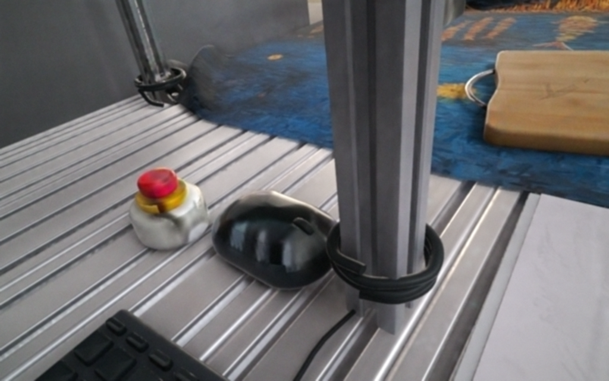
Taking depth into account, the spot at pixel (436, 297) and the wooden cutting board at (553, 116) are 22.0 centimeters apart.
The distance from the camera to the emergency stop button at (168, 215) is 25.2 centimeters.
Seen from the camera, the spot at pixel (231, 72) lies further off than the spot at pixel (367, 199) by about 44.1 centimeters.
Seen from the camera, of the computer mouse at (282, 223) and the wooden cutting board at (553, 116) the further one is the wooden cutting board.
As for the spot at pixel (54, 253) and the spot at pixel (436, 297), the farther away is the spot at pixel (54, 253).
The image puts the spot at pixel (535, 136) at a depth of 30.4 centimeters.
